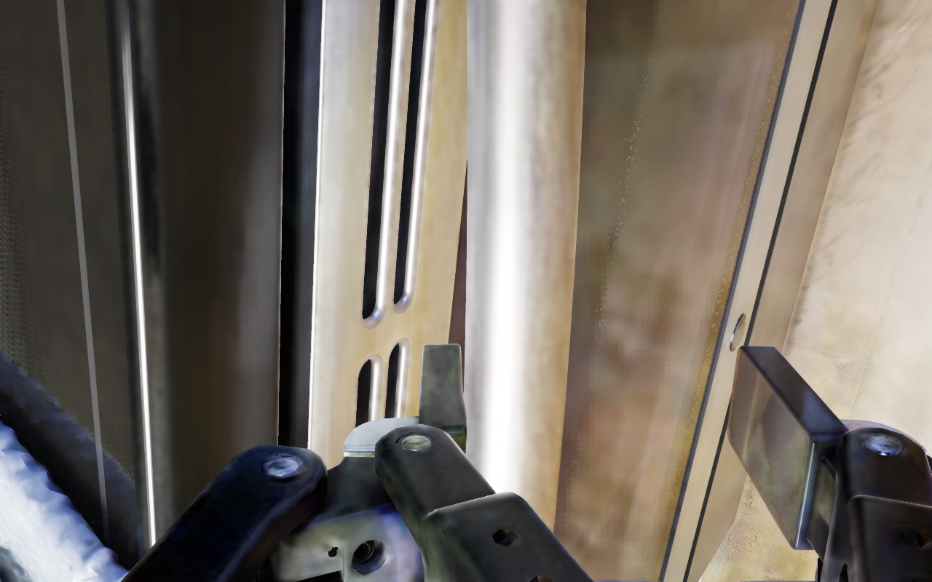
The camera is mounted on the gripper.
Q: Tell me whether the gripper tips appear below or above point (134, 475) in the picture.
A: above
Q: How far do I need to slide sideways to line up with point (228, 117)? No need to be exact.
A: left: 7 cm
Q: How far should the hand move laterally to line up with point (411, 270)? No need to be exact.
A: left: 4 cm
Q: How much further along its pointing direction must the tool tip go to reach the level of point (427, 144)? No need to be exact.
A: 8 cm
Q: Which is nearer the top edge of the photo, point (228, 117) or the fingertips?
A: point (228, 117)
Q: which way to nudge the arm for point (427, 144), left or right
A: left
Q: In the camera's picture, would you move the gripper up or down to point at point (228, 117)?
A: up
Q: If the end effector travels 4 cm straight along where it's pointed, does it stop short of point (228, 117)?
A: no
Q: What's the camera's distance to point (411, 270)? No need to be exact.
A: 25 cm
